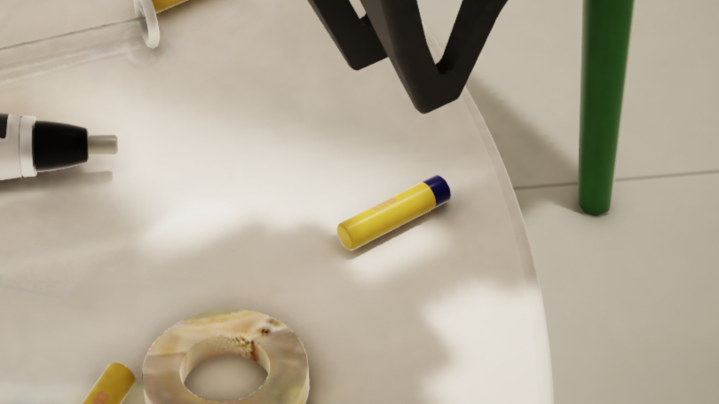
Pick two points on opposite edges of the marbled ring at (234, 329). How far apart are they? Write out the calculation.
True span ≈ 4.9 cm
Opposite edges: (145, 356), (306, 356)
Apparent span = 306 - 145 = 161 px
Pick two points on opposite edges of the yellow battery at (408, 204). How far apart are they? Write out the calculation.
True span ≈ 4.2 cm
Opposite edges: (339, 239), (448, 185)
Apparent span = sqrt((448 - 339)^2 + (239 - 185)^2) = 122 px
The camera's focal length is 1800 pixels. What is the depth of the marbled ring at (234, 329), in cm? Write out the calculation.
Distance = focal length * true span / apparent span = 1800 * 4.9 / 161 = 54.8 cm
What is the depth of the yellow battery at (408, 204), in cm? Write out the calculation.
Distance = focal length * true span / apparent span = 1800 * 4.2 / 122 = 62.0 cm
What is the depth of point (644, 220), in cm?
164.7
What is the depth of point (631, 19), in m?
1.522
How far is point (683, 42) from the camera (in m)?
1.852
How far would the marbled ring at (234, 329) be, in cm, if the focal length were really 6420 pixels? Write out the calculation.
Distance = focal length * true span / apparent span = 6420 * 4.9 / 161 = 195.4 cm
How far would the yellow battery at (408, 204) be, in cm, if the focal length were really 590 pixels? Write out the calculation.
Distance = focal length * true span / apparent span = 590 * 4.2 / 122 = 20.3 cm
